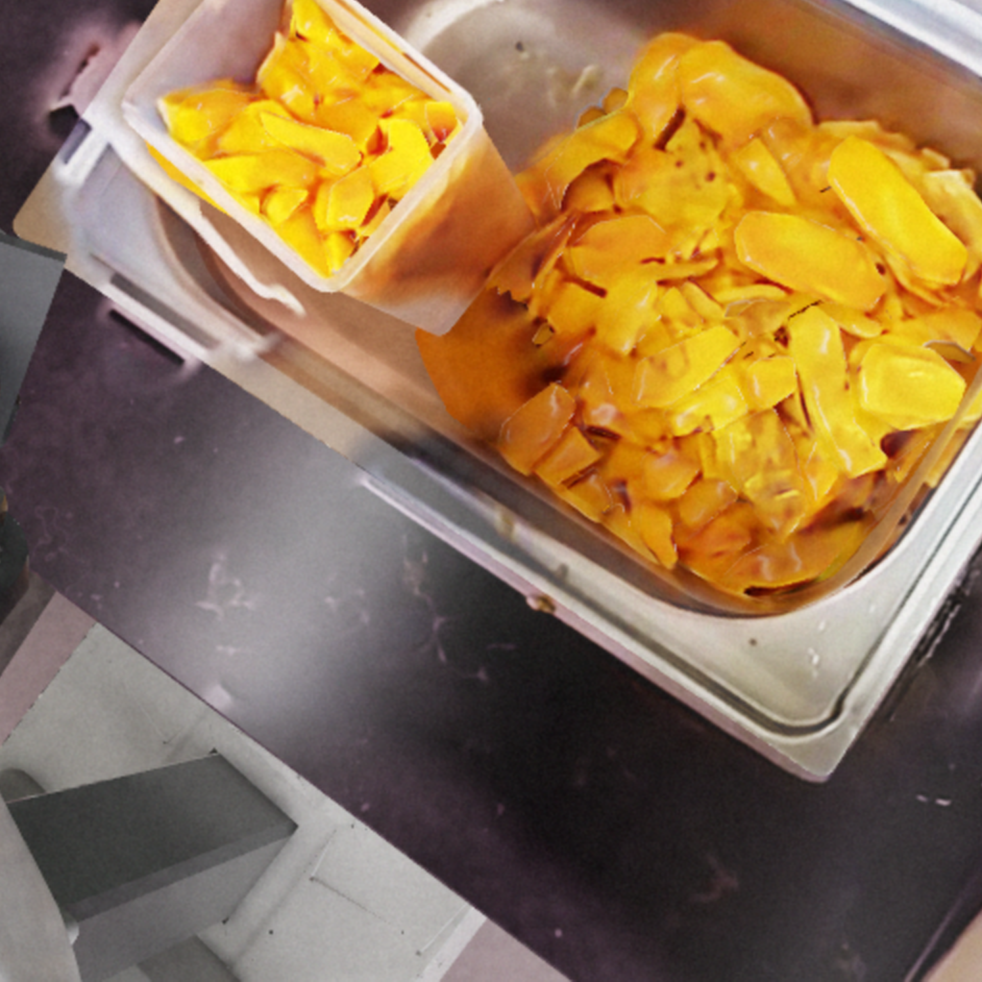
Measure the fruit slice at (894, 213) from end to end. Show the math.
True size ≈ 10.3 cm
Endpoints: (839, 144), (951, 284)
Size in pixels = √((951 - 839)² + (284 - 144)²) = 179 px
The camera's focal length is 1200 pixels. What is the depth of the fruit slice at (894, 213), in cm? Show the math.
Distance from the camera = focal length × true size / size in pixels = 1200 × 10.3 / 179 = 69.1 cm
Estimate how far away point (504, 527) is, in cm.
58.5
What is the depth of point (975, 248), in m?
0.671
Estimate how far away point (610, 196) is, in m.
0.737
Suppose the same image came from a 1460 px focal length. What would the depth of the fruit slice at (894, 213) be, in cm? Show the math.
Distance from the camera = focal length × true size / size in pixels = 1460 × 10.3 / 179 = 84.0 cm
